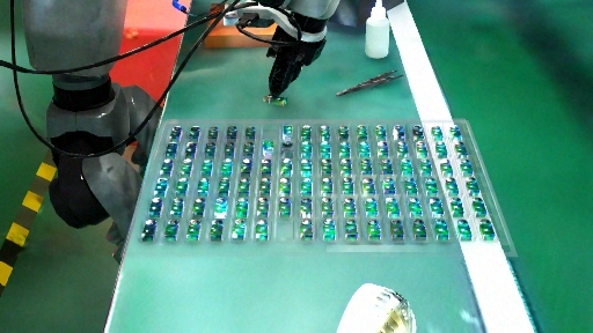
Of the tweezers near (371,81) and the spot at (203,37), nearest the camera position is the spot at (203,37).
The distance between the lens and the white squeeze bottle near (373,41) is 1281 millimetres.
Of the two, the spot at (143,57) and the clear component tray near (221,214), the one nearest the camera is the clear component tray near (221,214).
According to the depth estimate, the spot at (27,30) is 1138 millimetres from the camera.
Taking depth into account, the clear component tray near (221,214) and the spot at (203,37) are 196 millimetres apart.
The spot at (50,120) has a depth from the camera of 1247 millimetres.
